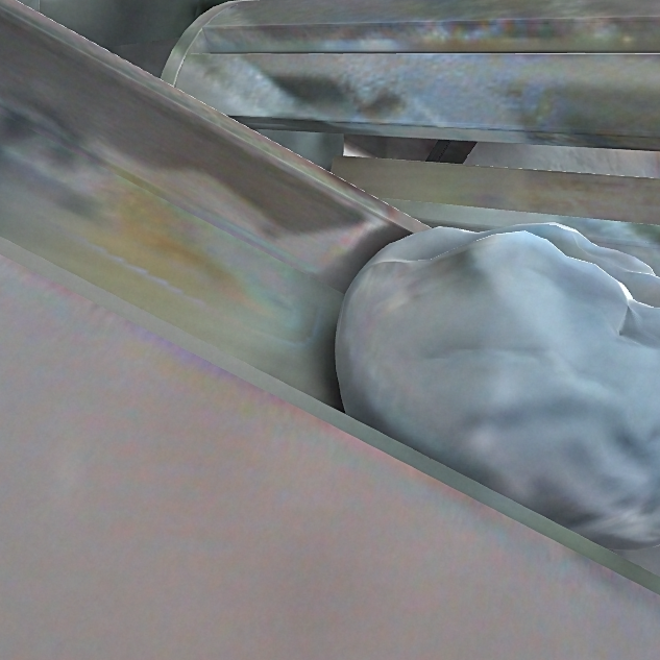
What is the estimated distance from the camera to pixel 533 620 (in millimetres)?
218

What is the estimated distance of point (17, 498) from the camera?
0.628 feet

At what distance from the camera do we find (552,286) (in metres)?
0.239

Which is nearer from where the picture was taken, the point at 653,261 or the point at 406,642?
the point at 406,642

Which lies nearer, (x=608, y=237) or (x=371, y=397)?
(x=371, y=397)

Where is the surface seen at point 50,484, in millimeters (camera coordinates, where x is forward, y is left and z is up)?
(196, 72, -40)

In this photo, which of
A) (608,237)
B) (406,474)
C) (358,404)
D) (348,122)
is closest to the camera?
(406,474)

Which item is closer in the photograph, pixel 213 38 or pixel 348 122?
pixel 348 122

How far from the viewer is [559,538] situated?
0.829ft

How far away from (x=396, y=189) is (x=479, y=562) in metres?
0.462

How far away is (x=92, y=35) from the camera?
111.9cm

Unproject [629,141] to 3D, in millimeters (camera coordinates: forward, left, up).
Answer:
(335, -155, 97)

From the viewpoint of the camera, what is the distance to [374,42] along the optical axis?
43.4cm

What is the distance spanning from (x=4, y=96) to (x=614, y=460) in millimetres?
315

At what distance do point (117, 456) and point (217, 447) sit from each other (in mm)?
28

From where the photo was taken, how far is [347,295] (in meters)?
0.304

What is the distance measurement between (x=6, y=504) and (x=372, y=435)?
114 mm

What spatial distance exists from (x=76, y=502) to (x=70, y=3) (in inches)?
41.44

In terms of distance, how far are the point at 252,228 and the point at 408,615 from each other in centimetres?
20.2

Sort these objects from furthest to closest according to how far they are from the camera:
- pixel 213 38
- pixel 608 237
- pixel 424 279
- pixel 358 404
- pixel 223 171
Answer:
pixel 213 38
pixel 608 237
pixel 223 171
pixel 358 404
pixel 424 279

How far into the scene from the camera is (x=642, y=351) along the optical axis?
0.777ft

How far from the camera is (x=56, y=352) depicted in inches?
8.44

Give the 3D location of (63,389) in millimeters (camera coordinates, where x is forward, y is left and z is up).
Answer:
(209, 75, -16)
